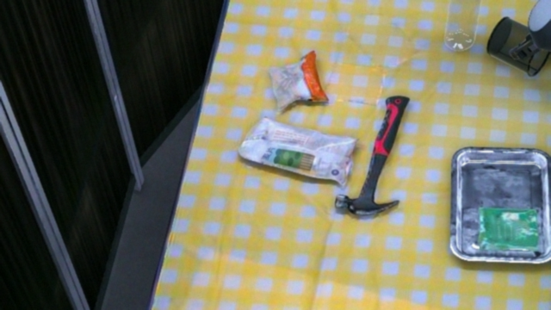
How far does the spot at pixel (352, 184) lie from the point of view of this shot in cm? Digits only.
237
Tell me how far into the scene the green flat packet seen at (496, 222) sits, measured from the camera. Measure in cm. Digits only.
229
Work out how far the spot at pixel (50, 6) is from the camera's viewpoint. Measure in cm. Digits only.
255
Estimate how far from the lens the white printed bag seen at (318, 148) is. Measure in cm. Digits only.
239
Range to the metal tray seen at (501, 188) in cm? Digits only.
234
Would you say the spot at pixel (454, 232) is behind the spot at pixel (149, 59), depth-wise, from the camera's view?
Nope
What depth does the camera see the clear bottle seen at (459, 25) at in cm? Digits only.
248
